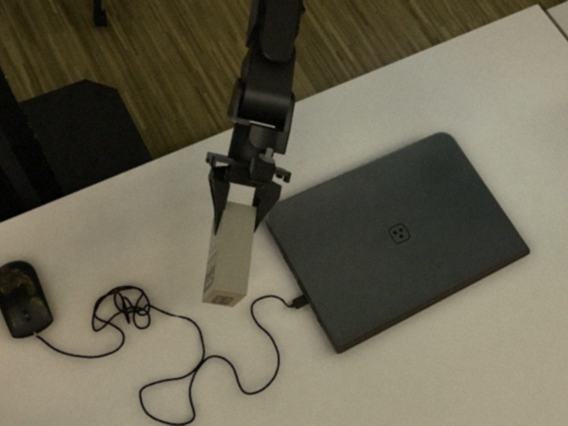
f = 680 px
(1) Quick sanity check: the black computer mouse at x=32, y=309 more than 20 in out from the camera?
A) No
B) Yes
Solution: B) Yes
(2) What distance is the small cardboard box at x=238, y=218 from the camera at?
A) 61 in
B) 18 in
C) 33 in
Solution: C) 33 in
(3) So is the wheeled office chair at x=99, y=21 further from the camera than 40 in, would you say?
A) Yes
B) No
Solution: A) Yes
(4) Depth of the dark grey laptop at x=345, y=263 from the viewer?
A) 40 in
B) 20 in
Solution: A) 40 in
